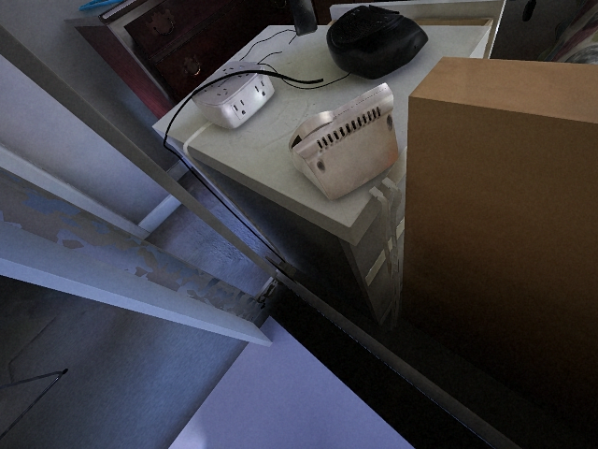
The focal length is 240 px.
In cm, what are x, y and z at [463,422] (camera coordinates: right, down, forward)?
(38.7, 45.7, 53.5)

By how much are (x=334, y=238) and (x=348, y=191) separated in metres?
0.080

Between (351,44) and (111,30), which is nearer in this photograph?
(351,44)

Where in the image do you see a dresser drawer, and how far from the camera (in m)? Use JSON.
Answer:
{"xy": [176, 22], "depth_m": 0.911}

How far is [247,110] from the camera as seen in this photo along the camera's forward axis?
0.378 meters

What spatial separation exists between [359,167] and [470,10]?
49.6 cm

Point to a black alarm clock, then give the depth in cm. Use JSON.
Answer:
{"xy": [351, 46], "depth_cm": 31.4}

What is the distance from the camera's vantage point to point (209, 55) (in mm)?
1026

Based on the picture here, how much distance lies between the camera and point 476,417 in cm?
53.1

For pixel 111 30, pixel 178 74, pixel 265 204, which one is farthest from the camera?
pixel 178 74

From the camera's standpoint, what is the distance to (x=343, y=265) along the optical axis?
0.395 meters

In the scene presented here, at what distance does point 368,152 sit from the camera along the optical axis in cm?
22.9

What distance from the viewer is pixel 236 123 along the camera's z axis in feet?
1.241

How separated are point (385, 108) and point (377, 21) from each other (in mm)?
184

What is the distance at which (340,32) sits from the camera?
33.6 cm

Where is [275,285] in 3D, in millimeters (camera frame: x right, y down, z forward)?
(-82, 239, 970)

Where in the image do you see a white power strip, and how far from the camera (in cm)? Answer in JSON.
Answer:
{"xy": [223, 108], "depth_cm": 35.7}

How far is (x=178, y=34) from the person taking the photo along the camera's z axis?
0.930 metres

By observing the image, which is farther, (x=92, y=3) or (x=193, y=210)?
(x=92, y=3)

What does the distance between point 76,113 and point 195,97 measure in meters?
0.163
